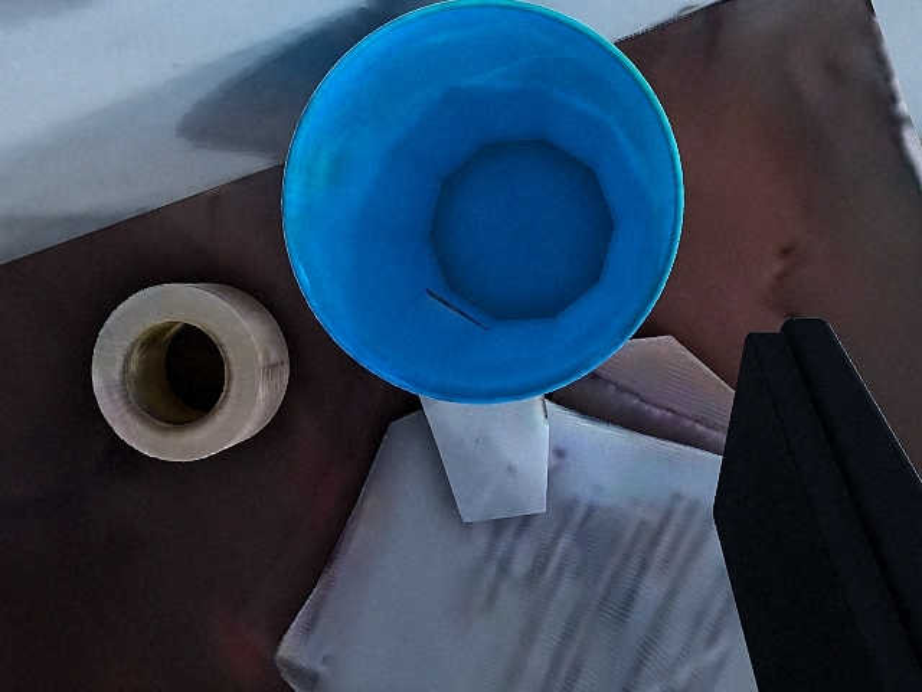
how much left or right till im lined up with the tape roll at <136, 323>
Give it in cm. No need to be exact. left by 7
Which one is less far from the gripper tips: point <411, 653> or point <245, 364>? point <245, 364>
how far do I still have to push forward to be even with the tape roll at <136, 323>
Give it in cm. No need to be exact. 15
